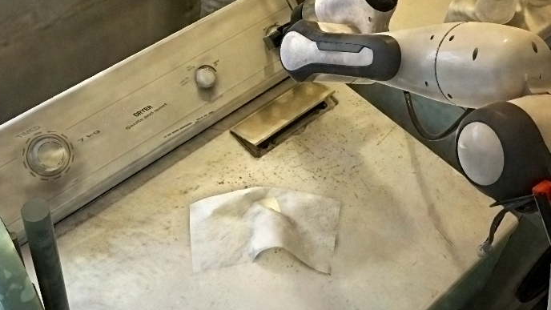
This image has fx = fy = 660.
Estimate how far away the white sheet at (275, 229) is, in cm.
114.9
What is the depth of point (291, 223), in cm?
116.5
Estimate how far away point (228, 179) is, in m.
1.233
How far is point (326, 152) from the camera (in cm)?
127.6
